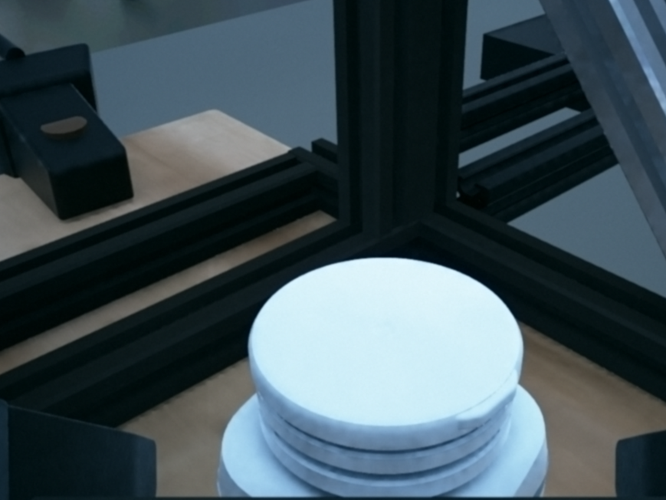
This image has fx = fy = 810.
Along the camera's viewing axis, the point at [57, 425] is 10 cm out.
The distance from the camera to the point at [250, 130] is 39 cm.
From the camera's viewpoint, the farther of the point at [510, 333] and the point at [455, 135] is the point at [455, 135].
